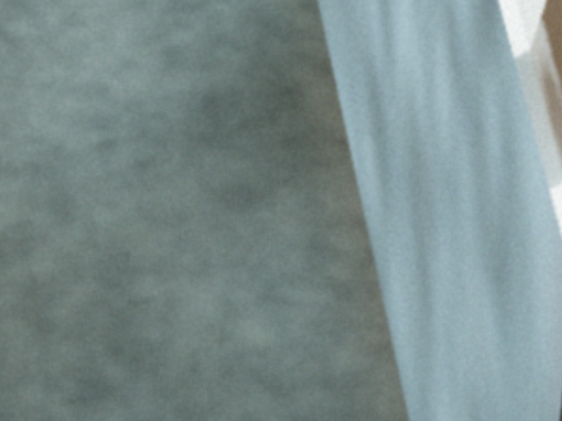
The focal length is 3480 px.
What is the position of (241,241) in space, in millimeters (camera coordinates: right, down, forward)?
(-58, 45, 5100)

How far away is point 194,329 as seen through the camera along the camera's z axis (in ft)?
16.335

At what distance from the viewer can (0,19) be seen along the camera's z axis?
213.29 inches

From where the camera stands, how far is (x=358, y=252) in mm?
5087

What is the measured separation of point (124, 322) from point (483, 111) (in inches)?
43.90

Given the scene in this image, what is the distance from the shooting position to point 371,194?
198.64 inches

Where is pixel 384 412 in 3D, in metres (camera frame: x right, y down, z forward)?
(0.145, 0.284, 4.877)

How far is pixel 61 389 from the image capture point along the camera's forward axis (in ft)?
16.069

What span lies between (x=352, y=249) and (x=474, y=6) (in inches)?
44.53

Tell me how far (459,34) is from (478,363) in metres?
0.405

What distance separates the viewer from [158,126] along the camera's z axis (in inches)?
207.11

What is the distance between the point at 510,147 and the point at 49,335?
128.0cm

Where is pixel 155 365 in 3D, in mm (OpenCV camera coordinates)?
(-178, 220, 4931)

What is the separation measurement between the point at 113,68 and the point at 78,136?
6.09 inches

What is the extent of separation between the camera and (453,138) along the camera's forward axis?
4.243 m

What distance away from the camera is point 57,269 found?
5.056 metres

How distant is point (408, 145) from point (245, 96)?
2.370 ft

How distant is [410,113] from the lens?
4583mm
